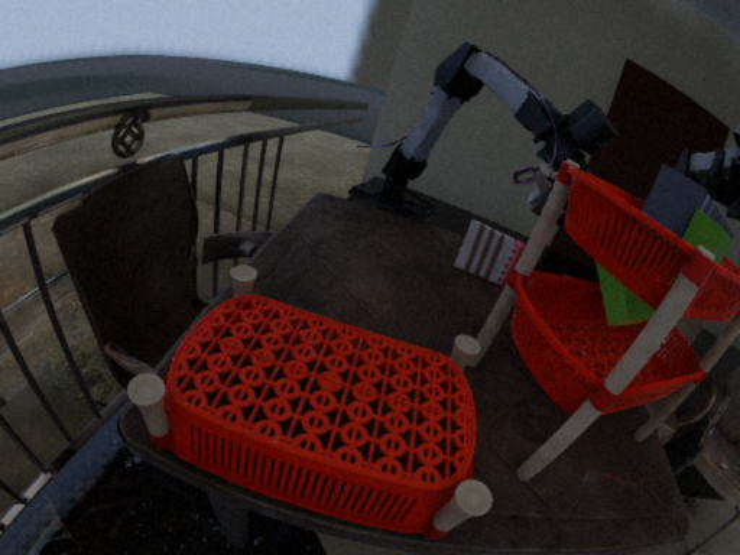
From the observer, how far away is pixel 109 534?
53.3 cm

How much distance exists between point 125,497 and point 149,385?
2.532 feet

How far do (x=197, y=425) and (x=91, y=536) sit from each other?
782 mm

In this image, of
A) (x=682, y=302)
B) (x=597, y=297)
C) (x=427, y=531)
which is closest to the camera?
(x=682, y=302)

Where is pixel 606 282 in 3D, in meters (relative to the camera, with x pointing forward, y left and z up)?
(0.427, -0.336, -0.007)

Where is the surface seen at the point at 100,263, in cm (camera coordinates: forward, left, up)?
(47.5, 45.2, 2.3)

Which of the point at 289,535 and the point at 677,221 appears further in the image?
the point at 289,535

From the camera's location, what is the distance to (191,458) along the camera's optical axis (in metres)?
0.26

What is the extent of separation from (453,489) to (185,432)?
0.23 meters

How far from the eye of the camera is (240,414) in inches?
10.19

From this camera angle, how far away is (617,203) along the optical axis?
0.24 meters

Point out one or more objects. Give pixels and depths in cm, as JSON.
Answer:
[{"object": "white leg", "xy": [541, 458], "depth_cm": 31.0}, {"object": "brown plastic chair", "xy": [126, 310], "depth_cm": 59.3}]

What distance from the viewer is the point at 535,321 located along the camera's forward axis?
324 mm

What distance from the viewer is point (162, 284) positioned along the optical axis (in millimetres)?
727

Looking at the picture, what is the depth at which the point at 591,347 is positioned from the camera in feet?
1.38

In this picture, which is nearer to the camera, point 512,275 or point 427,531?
point 427,531

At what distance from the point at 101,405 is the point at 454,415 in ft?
5.20

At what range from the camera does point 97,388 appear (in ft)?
4.03
